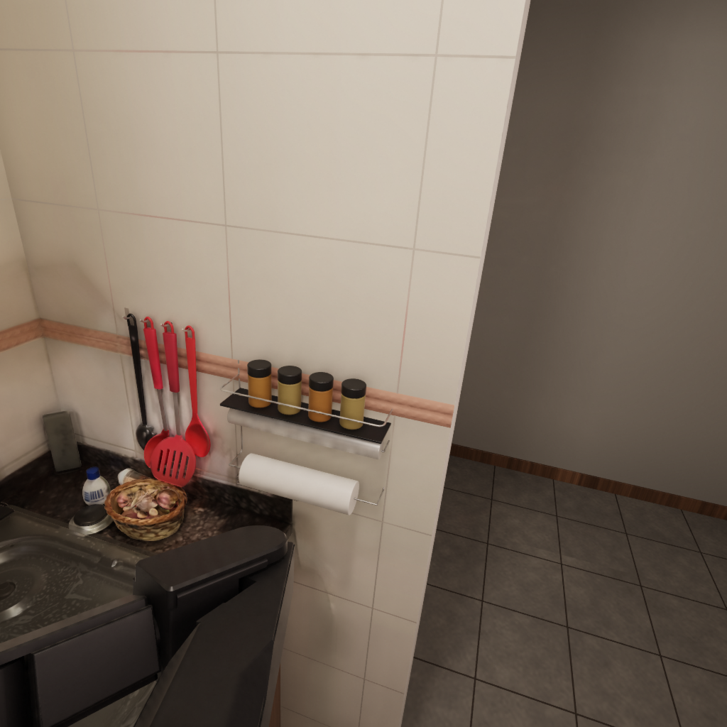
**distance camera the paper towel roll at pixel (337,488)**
Approx. 85 centimeters

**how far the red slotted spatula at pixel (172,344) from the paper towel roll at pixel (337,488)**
Approx. 43 centimeters

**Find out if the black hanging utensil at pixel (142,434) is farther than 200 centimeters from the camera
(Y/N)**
N

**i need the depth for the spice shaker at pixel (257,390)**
Approx. 84 centimeters

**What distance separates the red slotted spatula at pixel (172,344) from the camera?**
Approx. 91 centimeters

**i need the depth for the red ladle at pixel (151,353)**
Approx. 94 centimeters

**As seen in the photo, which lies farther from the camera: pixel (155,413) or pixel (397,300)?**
Pixel (155,413)

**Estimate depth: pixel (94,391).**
Approx. 106 centimeters

